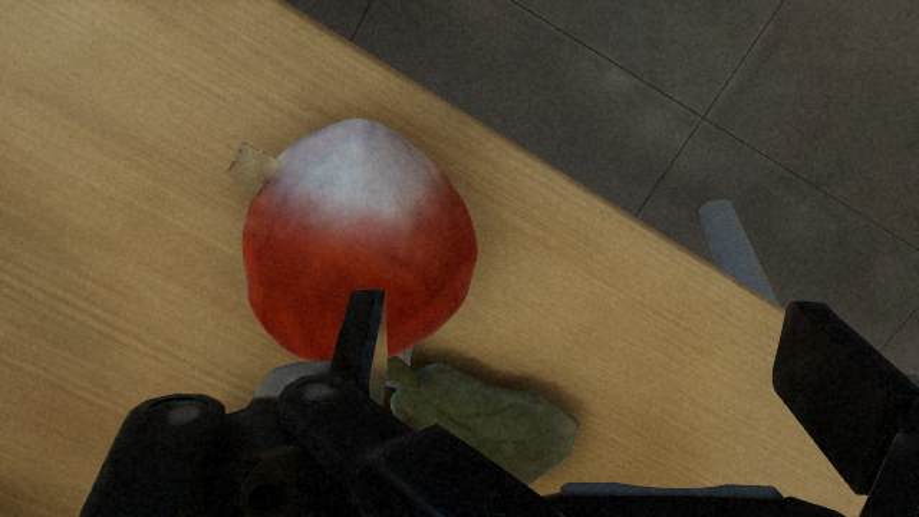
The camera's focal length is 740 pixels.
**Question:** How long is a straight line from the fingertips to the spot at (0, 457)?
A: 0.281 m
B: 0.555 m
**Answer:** A

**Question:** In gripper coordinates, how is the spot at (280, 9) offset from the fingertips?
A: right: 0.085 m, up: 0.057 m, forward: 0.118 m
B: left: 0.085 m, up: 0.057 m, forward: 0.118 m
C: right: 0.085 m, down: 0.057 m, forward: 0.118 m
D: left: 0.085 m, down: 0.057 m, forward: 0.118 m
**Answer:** B

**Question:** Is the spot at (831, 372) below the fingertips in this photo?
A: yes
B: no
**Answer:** A

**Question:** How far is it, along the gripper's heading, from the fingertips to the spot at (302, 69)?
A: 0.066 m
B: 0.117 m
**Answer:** B

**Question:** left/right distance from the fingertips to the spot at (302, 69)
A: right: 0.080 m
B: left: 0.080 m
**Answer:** B

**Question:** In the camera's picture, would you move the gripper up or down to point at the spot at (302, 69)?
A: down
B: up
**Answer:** B

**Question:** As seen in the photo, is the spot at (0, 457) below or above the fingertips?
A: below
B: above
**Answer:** A

